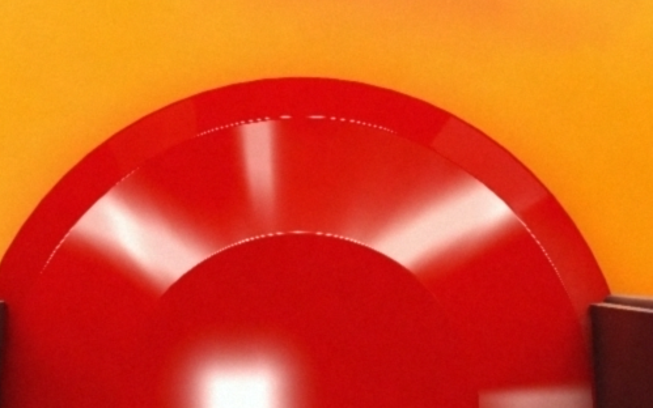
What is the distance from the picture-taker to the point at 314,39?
0.333ft

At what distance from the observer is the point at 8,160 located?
99 mm

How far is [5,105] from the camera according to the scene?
0.100 meters

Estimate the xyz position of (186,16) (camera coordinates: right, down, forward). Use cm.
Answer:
(-1.1, -1.4, 10.1)

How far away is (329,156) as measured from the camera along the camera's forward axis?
0.255 ft

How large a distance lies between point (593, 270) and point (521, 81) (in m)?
0.026

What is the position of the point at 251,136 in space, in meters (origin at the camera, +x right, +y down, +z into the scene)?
(-0.004, -0.004, 0.078)

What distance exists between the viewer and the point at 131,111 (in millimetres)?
100

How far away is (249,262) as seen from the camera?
0.246ft

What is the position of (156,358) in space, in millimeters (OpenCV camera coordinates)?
(-9, 9, 74)

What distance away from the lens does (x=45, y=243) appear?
3.08 inches

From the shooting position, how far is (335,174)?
0.077m

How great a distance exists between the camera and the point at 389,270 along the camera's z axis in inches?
2.96
